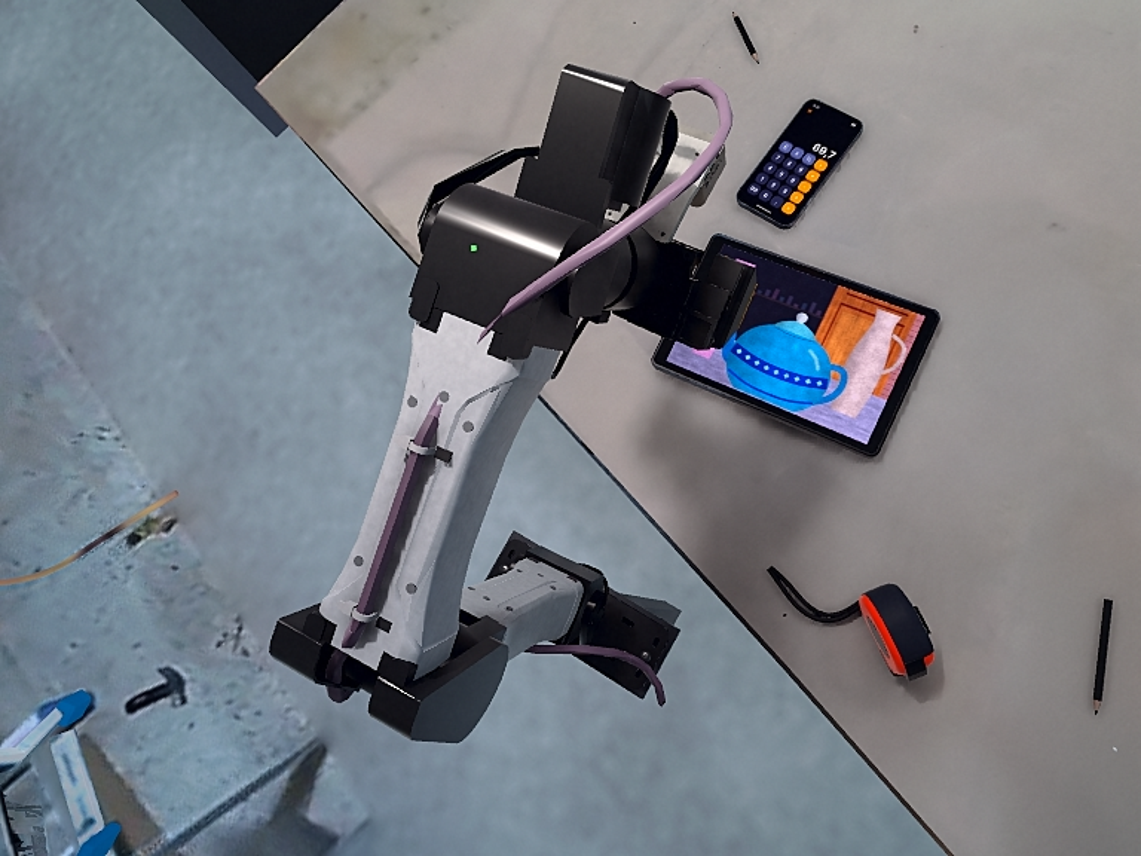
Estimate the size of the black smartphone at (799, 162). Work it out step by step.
Physical span ≈ 15.4 cm
Opposite edges: (759, 216), (839, 110)
Span in pixels = sqrt((839 - 759)^2 + (216 - 110)^2) = 133 px
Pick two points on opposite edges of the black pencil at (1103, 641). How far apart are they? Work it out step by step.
Physical span ≈ 10.5 cm
Opposite edges: (1095, 714), (1108, 599)
Span in pixels = sqrt((1108 - 1095)^2 + (714 - 599)^2) = 116 px
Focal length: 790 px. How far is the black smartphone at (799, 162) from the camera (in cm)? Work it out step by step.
Distance from the camera = focal length * physical span / span in pixels = 790 * 15.4 / 133 = 91.5 cm
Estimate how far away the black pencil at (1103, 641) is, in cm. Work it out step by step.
Distance from the camera = focal length * physical span / span in pixels = 790 * 10.5 / 116 = 71.5 cm
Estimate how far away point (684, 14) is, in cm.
98.6
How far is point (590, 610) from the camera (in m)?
0.709
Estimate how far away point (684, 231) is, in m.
0.920
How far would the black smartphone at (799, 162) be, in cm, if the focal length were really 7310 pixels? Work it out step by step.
Distance from the camera = focal length * physical span / span in pixels = 7310 * 15.4 / 133 = 846.4 cm
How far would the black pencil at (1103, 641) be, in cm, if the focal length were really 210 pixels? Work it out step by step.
Distance from the camera = focal length * physical span / span in pixels = 210 * 10.5 / 116 = 19.0 cm
